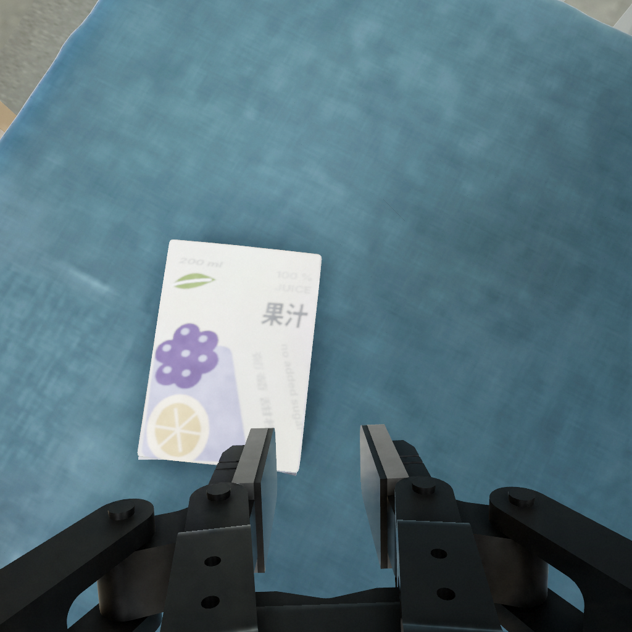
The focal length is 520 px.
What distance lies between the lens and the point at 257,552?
0.387 feet

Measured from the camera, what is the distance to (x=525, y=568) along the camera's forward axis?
0.10 metres

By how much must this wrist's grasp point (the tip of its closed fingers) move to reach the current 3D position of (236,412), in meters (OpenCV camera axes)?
(-0.031, -0.006, 0.052)

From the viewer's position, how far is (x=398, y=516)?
0.10 meters

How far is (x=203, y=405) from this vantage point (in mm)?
200

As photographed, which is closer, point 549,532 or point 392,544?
point 549,532

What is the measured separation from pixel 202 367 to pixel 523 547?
0.14 meters

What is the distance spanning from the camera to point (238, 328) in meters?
0.20

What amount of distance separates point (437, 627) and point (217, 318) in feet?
0.51

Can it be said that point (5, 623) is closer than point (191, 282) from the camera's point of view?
Yes

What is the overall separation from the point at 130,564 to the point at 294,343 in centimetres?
11.5

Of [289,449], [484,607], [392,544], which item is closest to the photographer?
[484,607]

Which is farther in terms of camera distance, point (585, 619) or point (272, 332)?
point (272, 332)

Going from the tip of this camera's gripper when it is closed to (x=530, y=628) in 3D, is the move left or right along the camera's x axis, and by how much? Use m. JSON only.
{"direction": "right", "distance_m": 0.039}

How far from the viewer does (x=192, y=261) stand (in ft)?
0.69

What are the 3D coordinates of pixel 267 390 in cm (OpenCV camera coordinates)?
(-1.9, 2.9, 20.1)

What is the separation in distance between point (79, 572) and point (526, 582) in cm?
8.1

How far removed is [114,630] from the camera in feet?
0.32

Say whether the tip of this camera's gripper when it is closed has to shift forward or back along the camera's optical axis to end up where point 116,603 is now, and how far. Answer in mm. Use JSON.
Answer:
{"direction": "back", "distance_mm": 49}

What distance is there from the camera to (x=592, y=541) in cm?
8.9

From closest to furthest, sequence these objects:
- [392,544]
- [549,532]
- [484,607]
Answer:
[484,607], [549,532], [392,544]

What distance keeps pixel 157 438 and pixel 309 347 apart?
0.221ft

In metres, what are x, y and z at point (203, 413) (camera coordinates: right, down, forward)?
(-0.043, 0.037, 0.199)

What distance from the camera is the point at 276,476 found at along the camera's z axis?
0.15 meters

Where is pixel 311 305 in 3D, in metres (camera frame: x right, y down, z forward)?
(-0.002, -0.004, 0.206)

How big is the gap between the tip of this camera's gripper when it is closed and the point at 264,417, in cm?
5.6
